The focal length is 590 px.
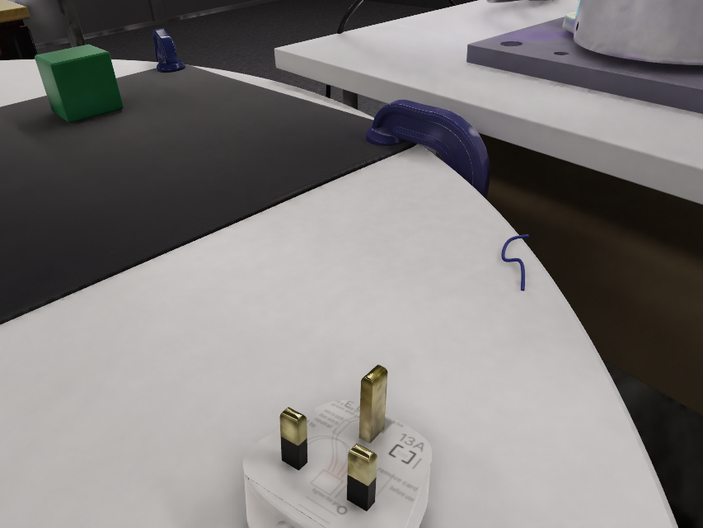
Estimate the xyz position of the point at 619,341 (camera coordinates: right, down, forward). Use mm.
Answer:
(256, 74, 576)

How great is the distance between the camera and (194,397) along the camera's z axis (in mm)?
217

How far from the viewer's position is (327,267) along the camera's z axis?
28.8cm

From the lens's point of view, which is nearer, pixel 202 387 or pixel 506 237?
pixel 202 387

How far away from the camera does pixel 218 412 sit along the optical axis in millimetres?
210

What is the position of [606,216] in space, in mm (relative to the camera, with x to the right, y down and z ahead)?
(227, -42, 535)

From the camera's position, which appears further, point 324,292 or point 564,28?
point 564,28

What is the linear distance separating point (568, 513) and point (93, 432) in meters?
0.158

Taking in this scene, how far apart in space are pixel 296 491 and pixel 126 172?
0.305 metres

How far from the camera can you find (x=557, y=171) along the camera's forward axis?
557mm

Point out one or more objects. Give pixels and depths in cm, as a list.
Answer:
- blue clamp (425, 130): 40.1 cm
- green cube (93, 90): 49.2 cm

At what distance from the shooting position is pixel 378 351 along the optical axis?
235 millimetres

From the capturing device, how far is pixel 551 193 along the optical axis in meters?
0.571

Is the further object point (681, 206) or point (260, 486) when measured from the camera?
point (681, 206)

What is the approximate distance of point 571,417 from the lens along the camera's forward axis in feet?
0.664

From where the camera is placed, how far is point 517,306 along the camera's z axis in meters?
0.255

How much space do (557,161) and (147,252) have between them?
0.397 meters

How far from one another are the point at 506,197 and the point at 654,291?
166 millimetres
